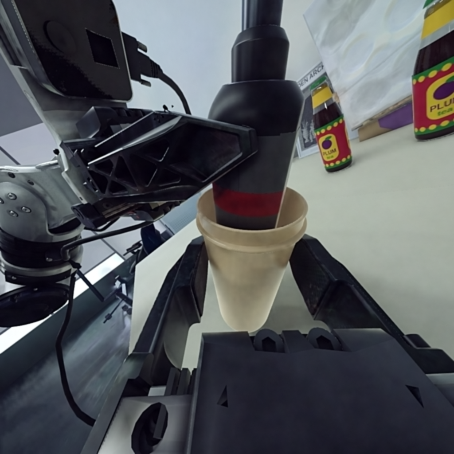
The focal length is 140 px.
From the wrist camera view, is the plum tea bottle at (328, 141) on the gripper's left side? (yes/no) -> No
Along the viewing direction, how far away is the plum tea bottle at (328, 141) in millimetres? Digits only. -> 299
